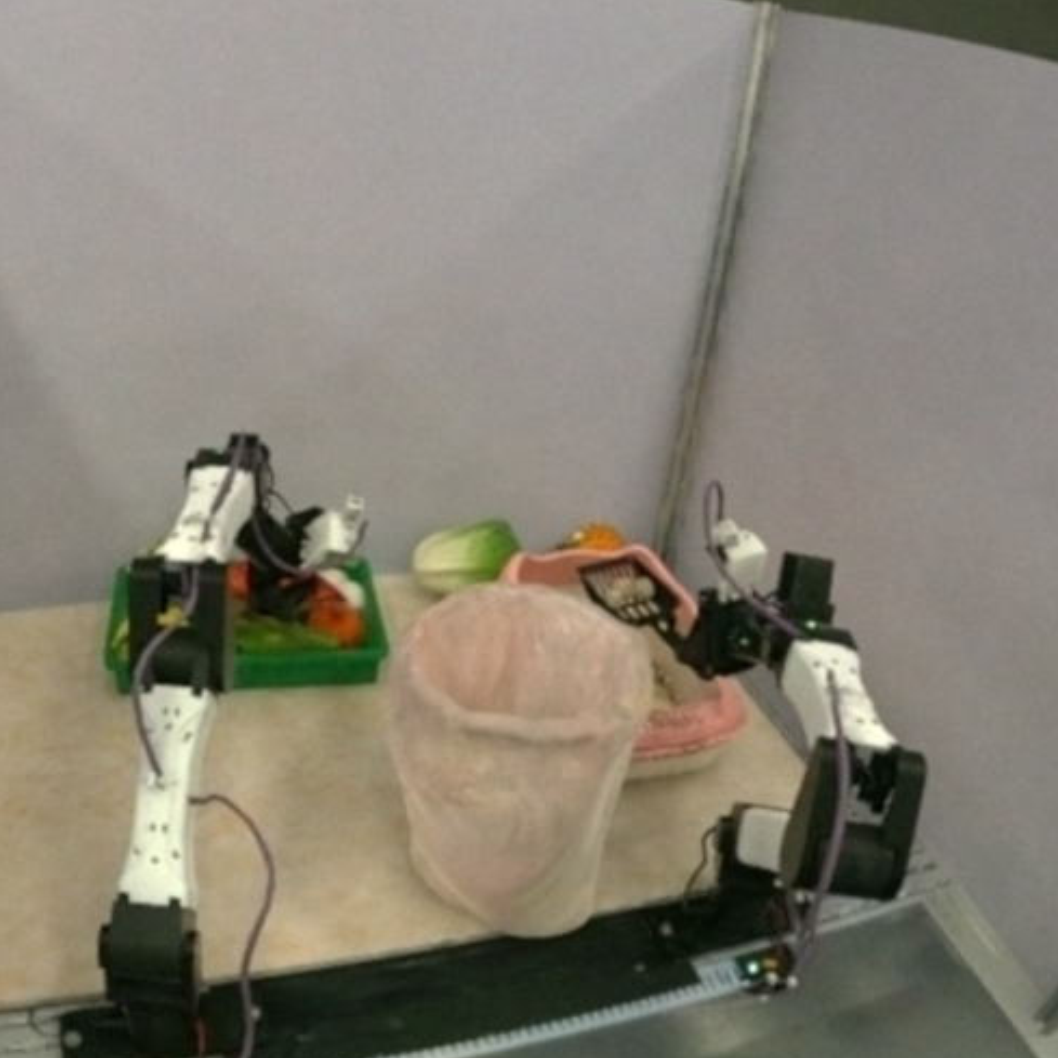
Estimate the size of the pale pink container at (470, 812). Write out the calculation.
True span ≈ 33.5 cm
Edges: (456, 904), (550, 589)
Apparent span = √((550 − 456)² + (904 − 589)²) = 329 px
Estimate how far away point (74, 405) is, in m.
1.300
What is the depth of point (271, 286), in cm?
128.2
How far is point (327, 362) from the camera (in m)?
1.375
